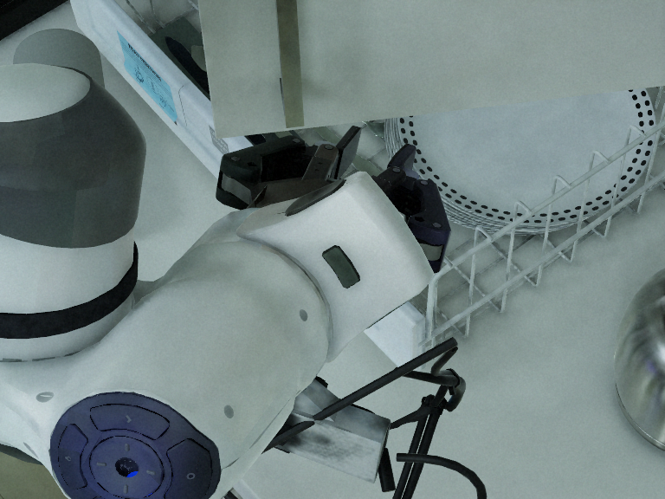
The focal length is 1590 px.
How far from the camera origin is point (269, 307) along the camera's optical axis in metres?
0.72

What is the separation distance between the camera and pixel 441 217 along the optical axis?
87.4 centimetres

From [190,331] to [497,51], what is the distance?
1.369 ft

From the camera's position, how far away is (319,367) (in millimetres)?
760

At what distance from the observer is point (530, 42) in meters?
1.02

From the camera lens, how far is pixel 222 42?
0.98m

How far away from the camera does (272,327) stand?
70.8cm

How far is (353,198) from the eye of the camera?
2.448ft

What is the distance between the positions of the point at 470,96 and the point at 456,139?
0.54 meters

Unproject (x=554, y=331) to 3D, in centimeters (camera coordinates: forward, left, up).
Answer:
(152.0, -21.2, -7.8)

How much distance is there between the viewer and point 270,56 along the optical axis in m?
1.00

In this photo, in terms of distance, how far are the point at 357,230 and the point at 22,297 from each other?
16.1 centimetres

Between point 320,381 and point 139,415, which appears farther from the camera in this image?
point 320,381

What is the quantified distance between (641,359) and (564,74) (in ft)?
1.32

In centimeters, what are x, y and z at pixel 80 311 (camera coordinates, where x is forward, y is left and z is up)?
(69.7, 11.0, -2.7)

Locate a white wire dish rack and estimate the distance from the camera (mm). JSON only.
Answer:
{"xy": [403, 326], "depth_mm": 1380}

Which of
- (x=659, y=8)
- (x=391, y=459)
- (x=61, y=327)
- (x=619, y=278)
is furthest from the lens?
(x=619, y=278)

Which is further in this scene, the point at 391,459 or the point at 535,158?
the point at 535,158
